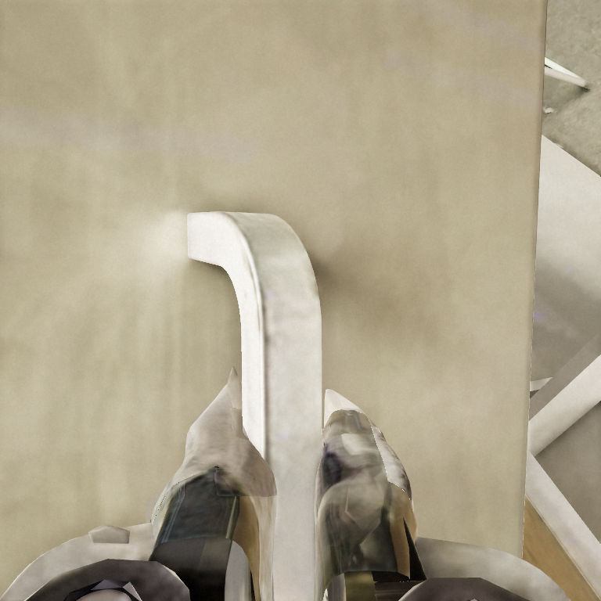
(1) Estimate how far pixel (19, 358) lies from pixel (463, 174) in the physical scene.
Solution: approx. 0.098 m
(2) Estimate how far pixel (52, 177) lies from pixel (88, 128) in the physical scene.
Solution: approx. 0.009 m
(3) Estimate how far pixel (361, 223) lies from pixel (0, 530) in the physical scene.
Solution: approx. 0.080 m
